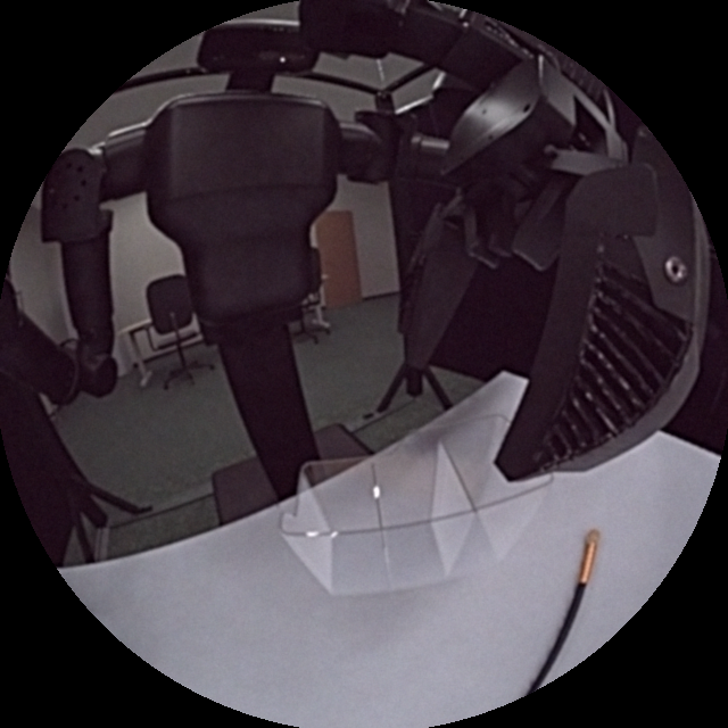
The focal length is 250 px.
Q1. Please compute the straight-line distance between the surface at (258,100) and the makeup brush at pixel (593,534). A rough figure will do.
A1. 54 cm

Q2. Estimate how far from the lens the surface at (531,334) is. A rough figure will do.
A2. 123 cm

Q3. Depth-wise, the surface at (262,156) or the surface at (540,324): which comes first?
A3. the surface at (262,156)

Q4. Work out how far the surface at (469,345) is from the camera's viewpoint. A rough figure will do.
A4. 165 cm

Q5. closer one? the surface at (477,339) / the makeup brush at pixel (593,534)
A5. the makeup brush at pixel (593,534)

Q6. whats closer to the camera the surface at (258,100) or the surface at (542,246)
A6. the surface at (542,246)

